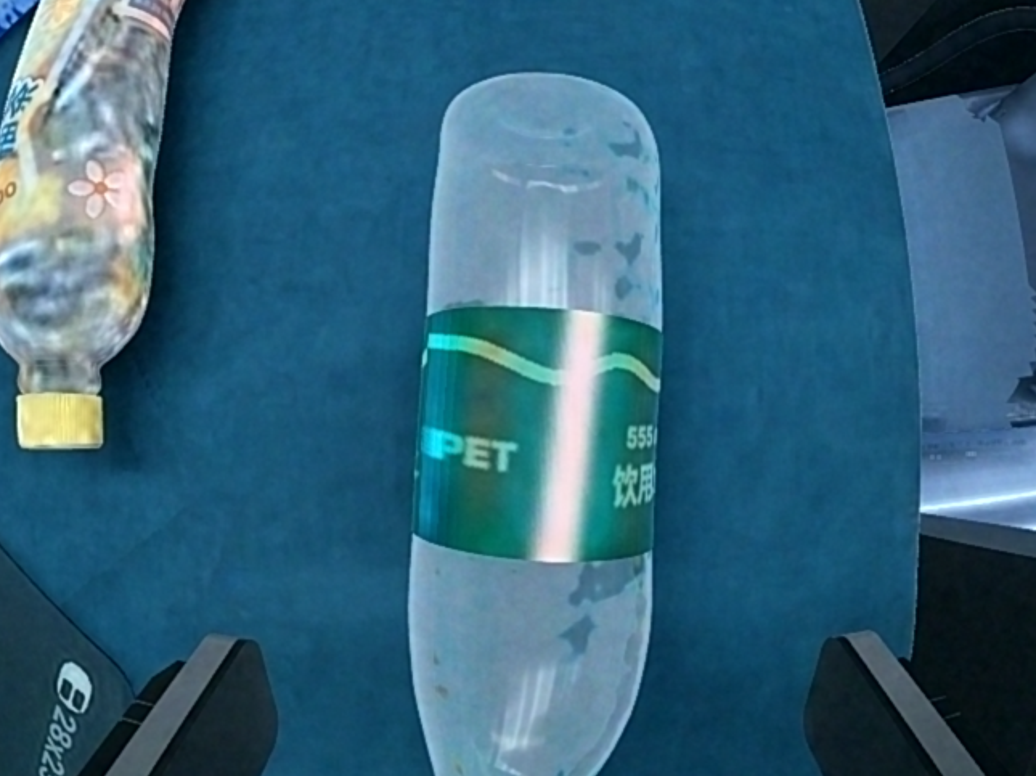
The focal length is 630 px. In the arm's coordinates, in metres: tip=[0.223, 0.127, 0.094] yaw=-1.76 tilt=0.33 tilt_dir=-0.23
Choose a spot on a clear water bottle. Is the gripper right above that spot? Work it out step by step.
Clear water bottle: at (572, 245)
Going straight down, the gripper lands at: (536, 611)
Error right in the image ≈ 0.008 m
Error up in the image ≈ 0.081 m
Image right, in the arm's axes = (cos(yaw), sin(yaw)) = (cos(-1.76), sin(-1.76)) = (-0.188, -0.982)
Image up, in the arm's axes = (-sin(yaw), cos(yaw)) = (0.982, -0.188)
Move = error right × image right + error up × image up = 0.008 × (-0.188, -0.982) + 0.081 × (0.982, -0.188) = (0.078, -0.023) m
New position = tip + move = (0.223, 0.127) + (0.078, -0.023) = (0.301, 0.104) m
Length of the move = √(0.078² + (-0.023)²) = 0.081 m
Lined up (within 0.02 m)? 0.081 ≥ 0.02, so no
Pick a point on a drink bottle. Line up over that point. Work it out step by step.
Drink bottle: at (77, 114)
Going straight down, the gripper lands at: (536, 611)
Error right in the image ≈ -0.142 m
Error up in the image ≈ 0.129 m
Image right, in the arm's axes = (cos(yaw), sin(yaw)) = (cos(-1.76), sin(-1.76)) = (-0.188, -0.982)
Image up, in the arm's axes = (-sin(yaw), cos(yaw)) = (0.982, -0.188)
Move = error right × image right + error up × image up = -0.142 × (-0.188, -0.982) + 0.129 × (0.982, -0.188) = (0.153, 0.115) m
New position = tip + move = (0.223, 0.127) + (0.153, 0.115) = (0.376, 0.242) m
Length of the move = √(0.153² + 0.115²) = 0.191 m
Already lined up (within 0.02 m)? 0.191 ≥ 0.02, so no
